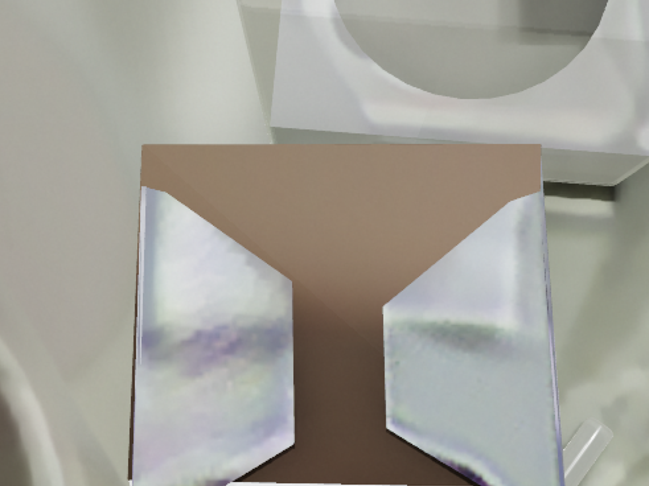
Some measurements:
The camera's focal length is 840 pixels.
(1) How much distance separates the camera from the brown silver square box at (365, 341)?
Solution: The brown silver square box at (365, 341) lies at roughly 14.9 centimeters from the camera.
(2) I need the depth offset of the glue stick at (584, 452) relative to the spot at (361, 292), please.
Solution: The range offset of the glue stick at (584, 452) beyond the spot at (361, 292) is 5.3 centimeters.
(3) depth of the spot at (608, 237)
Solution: The range from the camera to the spot at (608, 237) is 22.3 centimeters.
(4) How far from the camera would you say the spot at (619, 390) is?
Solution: The z-distance from the camera to the spot at (619, 390) is 21.6 centimeters.
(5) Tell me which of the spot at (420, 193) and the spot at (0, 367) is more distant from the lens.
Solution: Of the spot at (420, 193) and the spot at (0, 367), the camera is farther from the spot at (0, 367).
